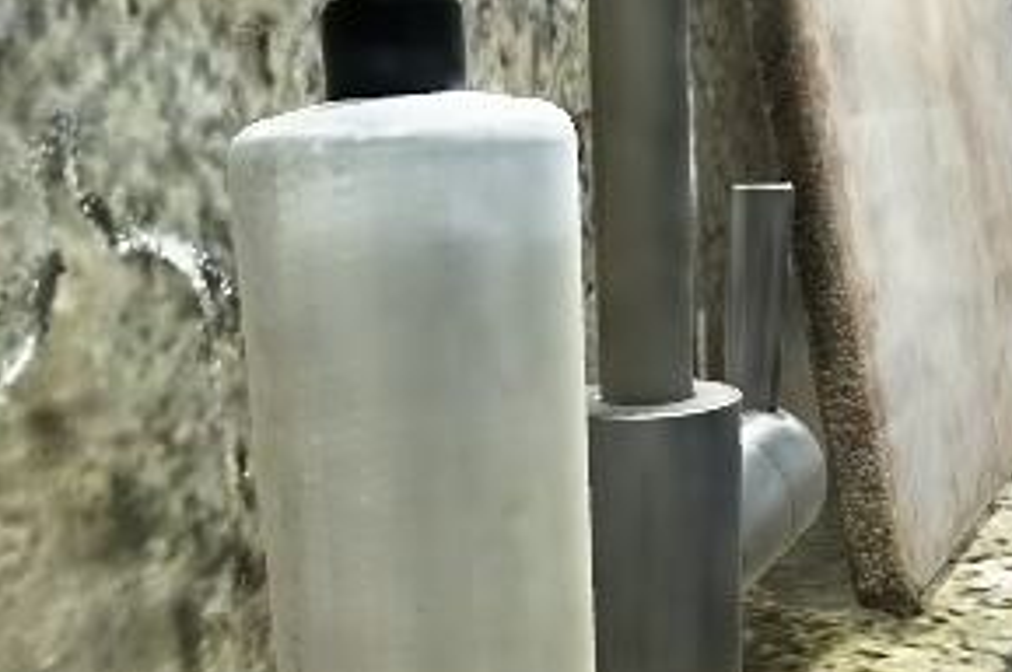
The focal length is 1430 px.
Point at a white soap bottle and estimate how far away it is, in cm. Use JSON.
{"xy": [456, 271], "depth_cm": 22.7}
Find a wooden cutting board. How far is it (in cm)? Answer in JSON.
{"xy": [873, 12], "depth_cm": 51.0}
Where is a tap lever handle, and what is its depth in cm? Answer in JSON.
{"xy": [758, 271], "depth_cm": 42.1}
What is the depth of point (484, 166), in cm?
22.4
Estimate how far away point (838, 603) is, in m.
0.50
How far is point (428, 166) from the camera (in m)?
0.22
